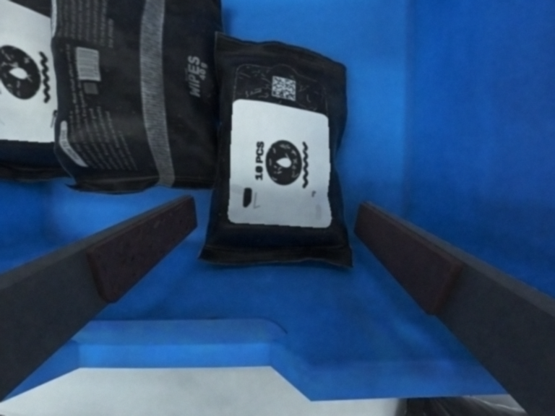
Operator: In the camera on the hand, the point at column 152, row 36 is how much up or down from the gripper center line in inches? No need to be exact.
Robot: Offset is 4 inches up.
Operator: In the camera on the hand, the point at column 31, row 112 is how much up or down from the gripper center line in inches? No need to be exact.
Robot: Offset is 2 inches up.
Operator: In the camera on the hand, the point at column 251, row 79 is how much up or down from the gripper center line in inches? No need to be exact.
Robot: Offset is 3 inches up.
Operator: left or right of the jaws: the point at column 152, row 36
Robot: Easy: left.
Operator: Align with the point at column 251, row 79: left or right?
Robot: Should be left.
Operator: For alignment with the point at column 31, row 112, what lateral step should the arm take in inches? No need to be exact.
Robot: Looks like 5 inches left.
Operator: How far back from the lens is the point at column 152, row 36 in inches? No need to be exact.
Robot: Roughly 3 inches.
